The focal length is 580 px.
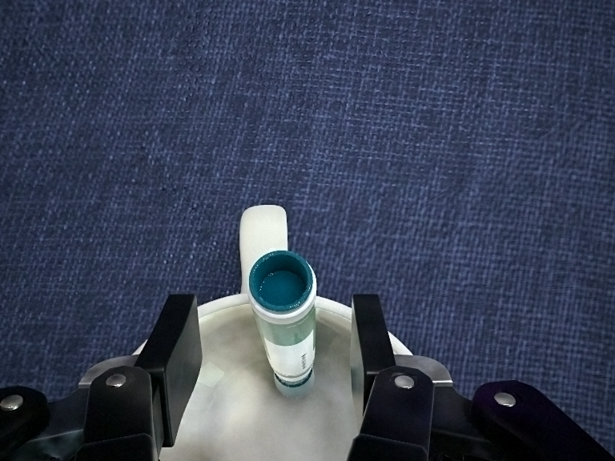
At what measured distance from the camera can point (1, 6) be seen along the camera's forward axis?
0.294 metres

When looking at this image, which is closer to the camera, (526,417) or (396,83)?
(526,417)

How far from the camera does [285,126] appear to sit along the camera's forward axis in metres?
0.287

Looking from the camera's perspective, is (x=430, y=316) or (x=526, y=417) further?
(x=430, y=316)

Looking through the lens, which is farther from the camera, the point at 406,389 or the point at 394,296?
the point at 394,296

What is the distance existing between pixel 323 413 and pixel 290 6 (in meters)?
0.199

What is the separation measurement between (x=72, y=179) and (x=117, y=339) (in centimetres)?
8.0

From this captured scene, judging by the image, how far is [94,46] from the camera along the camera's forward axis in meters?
0.292

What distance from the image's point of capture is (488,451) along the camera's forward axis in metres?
0.107

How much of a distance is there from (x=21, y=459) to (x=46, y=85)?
0.228m

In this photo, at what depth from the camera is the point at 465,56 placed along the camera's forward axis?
0.957ft

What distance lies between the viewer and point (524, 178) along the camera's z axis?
28.4cm

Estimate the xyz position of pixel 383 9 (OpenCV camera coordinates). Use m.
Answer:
(0.038, -0.112, 0.295)

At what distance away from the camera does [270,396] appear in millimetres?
262

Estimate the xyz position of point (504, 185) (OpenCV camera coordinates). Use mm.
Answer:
(95, -22, 283)

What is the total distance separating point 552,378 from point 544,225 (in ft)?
0.236

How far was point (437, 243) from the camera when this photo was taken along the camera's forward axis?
27.9cm

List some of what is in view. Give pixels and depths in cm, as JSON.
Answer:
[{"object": "marker", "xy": [287, 333], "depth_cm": 15.4}]
